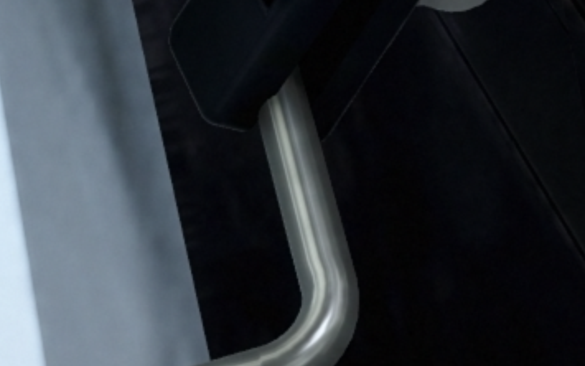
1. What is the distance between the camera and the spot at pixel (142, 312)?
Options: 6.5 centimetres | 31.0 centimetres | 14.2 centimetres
31.0 centimetres
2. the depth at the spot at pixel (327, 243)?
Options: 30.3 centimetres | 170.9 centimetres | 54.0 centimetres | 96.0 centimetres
30.3 centimetres
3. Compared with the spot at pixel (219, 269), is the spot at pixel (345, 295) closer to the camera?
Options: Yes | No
Yes
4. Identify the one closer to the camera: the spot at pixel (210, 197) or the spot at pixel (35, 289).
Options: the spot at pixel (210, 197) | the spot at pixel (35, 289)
the spot at pixel (35, 289)
